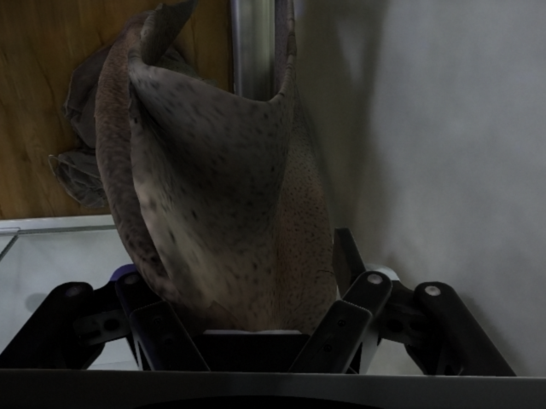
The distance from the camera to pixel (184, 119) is 12.9 cm.
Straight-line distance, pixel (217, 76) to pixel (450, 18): 116.6 cm.
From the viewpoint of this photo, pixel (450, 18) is 15.3 cm away.
